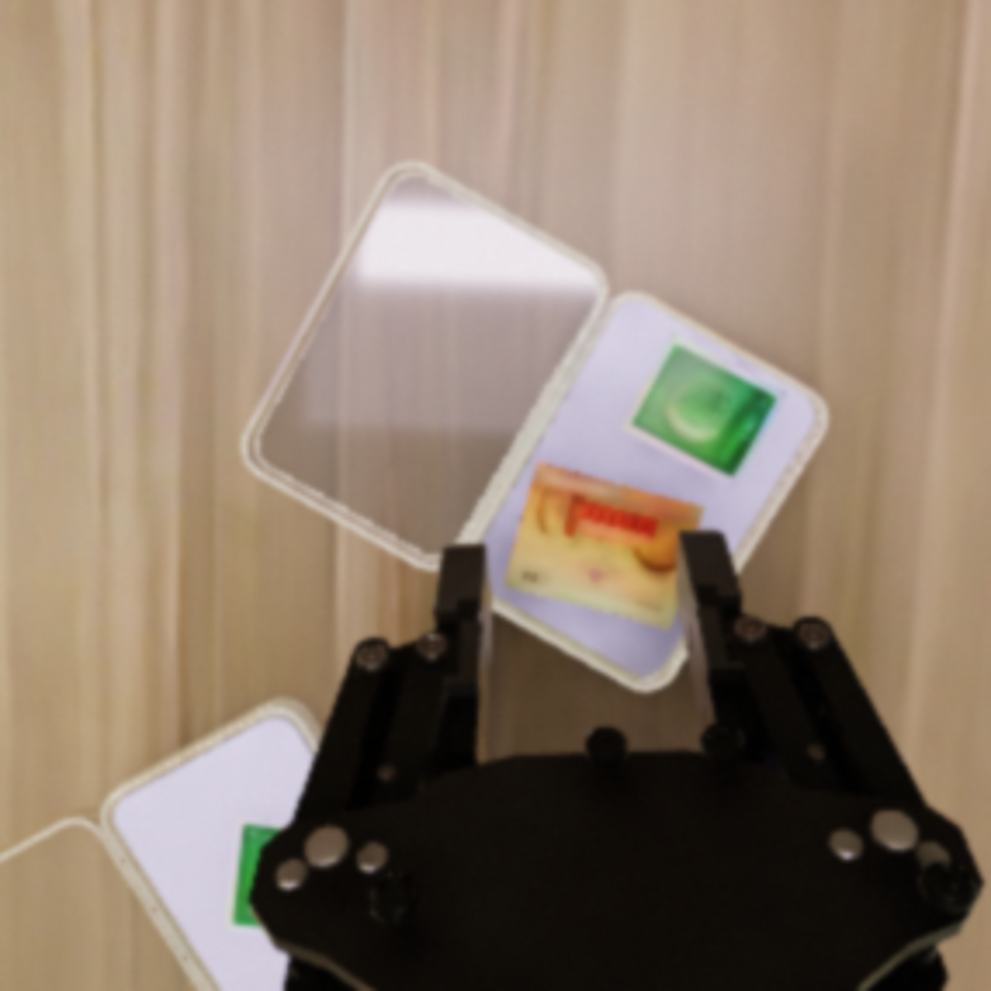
1. Closer to the TCP: the orange stamp at pixel x=573, y=563 or the hinged plastic container at pixel x=427, y=285?
orange stamp
2. How far does the green stamp at pixel x=718, y=414 sit to either side of the jaws? Give it in inches. Number only. Count right as positive.
1.3
3. Distance from the end of the fingers to the point at x=712, y=251, please. Give it in inches. Number only.
3.4
4. How far to go forward till I'm level with the green stamp at pixel x=718, y=414? Give it in inches. Number only.
1.8
